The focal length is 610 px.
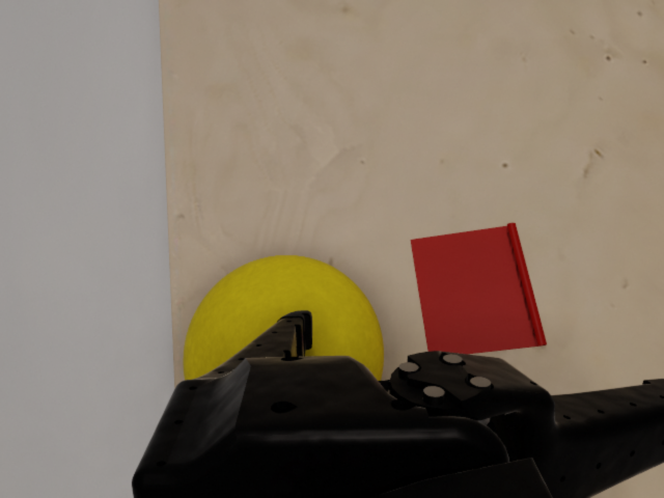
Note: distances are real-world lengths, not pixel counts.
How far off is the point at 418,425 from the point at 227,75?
0.22m

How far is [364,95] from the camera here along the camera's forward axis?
27.4 cm

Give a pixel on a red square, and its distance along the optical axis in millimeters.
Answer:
(460, 284), 245 millimeters

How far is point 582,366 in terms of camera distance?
231 millimetres

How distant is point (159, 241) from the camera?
28.1 cm

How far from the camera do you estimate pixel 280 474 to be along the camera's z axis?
4.03 inches

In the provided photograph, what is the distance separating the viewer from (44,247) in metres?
0.29

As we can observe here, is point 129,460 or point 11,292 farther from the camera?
point 11,292

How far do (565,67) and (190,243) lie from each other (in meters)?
0.18

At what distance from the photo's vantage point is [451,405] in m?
0.11

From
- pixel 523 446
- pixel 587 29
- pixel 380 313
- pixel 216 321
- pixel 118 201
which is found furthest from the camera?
pixel 118 201

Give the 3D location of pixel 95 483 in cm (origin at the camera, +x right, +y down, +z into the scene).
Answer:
(-9.8, 9.8, 25.5)

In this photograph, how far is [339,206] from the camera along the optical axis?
0.26 metres

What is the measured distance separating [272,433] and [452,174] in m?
0.18

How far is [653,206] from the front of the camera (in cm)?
24.4

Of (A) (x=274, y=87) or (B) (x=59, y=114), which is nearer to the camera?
(A) (x=274, y=87)

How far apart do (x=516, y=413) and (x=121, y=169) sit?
0.23 m

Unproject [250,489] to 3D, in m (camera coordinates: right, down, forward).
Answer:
(-0.014, 0.040, 0.103)
